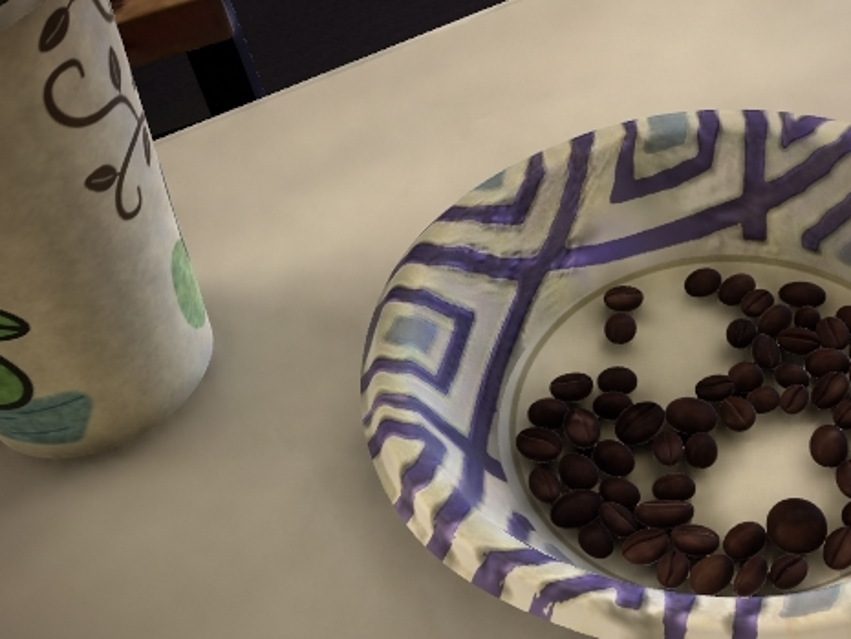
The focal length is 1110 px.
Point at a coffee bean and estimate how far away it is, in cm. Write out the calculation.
Pixel: (571, 513)
Edge pixels: (551, 521), (600, 497)
Apparent span = sqrt((600 - 551)**2 + (521 - 497)**2) = 55 px
True span ~ 1.2 cm
Depth = focal length * true span / apparent span = 1110 * 1.2 / 55 = 24.2 cm
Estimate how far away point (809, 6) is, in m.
0.375
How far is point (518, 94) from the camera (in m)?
0.358
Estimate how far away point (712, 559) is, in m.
0.223
